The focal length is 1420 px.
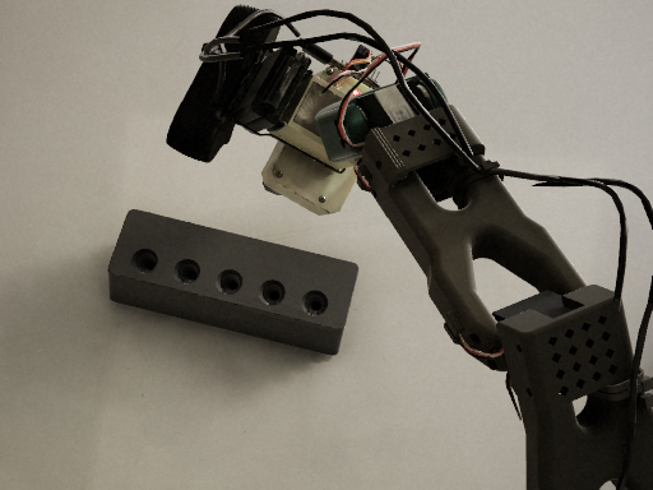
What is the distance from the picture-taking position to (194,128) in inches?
30.64

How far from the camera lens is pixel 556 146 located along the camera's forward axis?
96.7 centimetres

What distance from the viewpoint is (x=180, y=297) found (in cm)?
84.8

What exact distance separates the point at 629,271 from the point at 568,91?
14.6 cm

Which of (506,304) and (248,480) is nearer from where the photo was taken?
(248,480)

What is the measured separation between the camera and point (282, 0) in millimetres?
1009

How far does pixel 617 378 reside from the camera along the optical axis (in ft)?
1.972

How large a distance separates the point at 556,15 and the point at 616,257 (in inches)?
7.99

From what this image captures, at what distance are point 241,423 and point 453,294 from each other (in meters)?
0.252

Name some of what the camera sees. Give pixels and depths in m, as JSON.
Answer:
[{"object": "dark grey marker holder", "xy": [251, 274], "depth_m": 0.851}]

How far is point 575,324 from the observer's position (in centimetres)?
58.8

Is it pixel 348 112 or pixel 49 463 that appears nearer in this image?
pixel 348 112

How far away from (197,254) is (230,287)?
33 mm

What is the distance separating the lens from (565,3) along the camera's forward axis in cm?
103.5

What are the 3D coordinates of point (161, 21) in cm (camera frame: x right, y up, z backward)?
(-11.5, 15.6, -98.9)

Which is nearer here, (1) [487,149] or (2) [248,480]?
(2) [248,480]

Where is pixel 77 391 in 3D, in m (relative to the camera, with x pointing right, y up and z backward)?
(-0.147, -0.086, -0.838)

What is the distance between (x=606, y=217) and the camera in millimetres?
941
